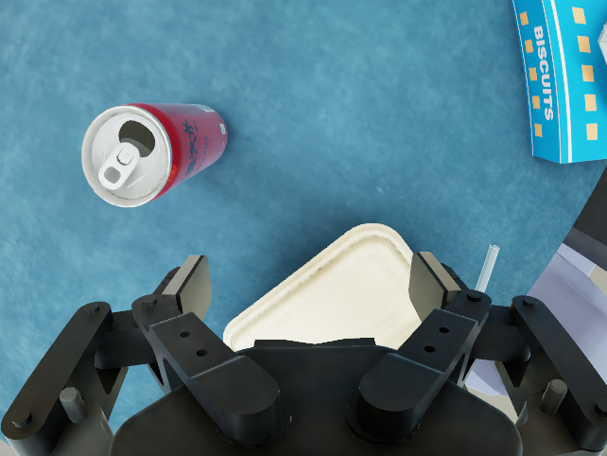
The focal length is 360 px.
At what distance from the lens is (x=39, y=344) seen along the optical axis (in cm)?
38.6

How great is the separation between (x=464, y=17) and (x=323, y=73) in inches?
5.76

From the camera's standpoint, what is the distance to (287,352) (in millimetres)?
83

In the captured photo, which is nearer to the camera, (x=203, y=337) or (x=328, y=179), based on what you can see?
(x=203, y=337)

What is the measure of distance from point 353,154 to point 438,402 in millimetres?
271

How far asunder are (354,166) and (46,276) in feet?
1.211

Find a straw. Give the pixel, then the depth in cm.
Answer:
(494, 252), 33.5 cm

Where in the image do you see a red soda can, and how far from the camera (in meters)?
(164, 145), 0.172 meters

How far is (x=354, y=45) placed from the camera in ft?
0.936

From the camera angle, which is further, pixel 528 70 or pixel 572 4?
pixel 528 70

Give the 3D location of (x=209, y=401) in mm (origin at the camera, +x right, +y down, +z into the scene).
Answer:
(-17, 31, 59)

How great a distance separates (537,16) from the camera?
0.236m

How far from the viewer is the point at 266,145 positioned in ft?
1.026

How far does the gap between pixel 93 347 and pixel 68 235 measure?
1.061 ft

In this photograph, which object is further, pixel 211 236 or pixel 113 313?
pixel 211 236

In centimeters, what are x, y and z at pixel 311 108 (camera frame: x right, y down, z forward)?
(0.7, -10.4, 30.3)

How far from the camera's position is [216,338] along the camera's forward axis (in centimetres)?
7.9

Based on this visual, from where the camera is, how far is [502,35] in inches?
10.91

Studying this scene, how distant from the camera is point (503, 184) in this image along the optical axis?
0.323m
